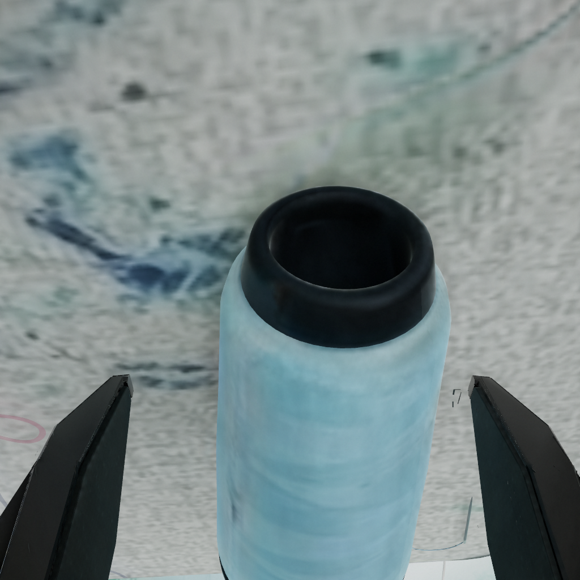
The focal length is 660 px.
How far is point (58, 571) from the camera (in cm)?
9.4
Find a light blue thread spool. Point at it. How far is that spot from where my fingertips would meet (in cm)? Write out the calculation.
Where the fingertips would meet: at (300, 381), depth ≈ 13.5 cm
Light blue thread spool: at (345, 360), depth ≈ 9.5 cm
Forward = object depth − fingertip depth = 9.5 − 13.5 = -4.0 cm
Right of the fingertips ≈ 0.6 cm
Down from the fingertips ≈ -0.9 cm
Straight-line distance = √(forward² + right² + down²) = √((-4.0)² + 0.6² + (-0.9)²) = 4.1 cm
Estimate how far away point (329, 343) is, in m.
0.09
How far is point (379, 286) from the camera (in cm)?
9.3
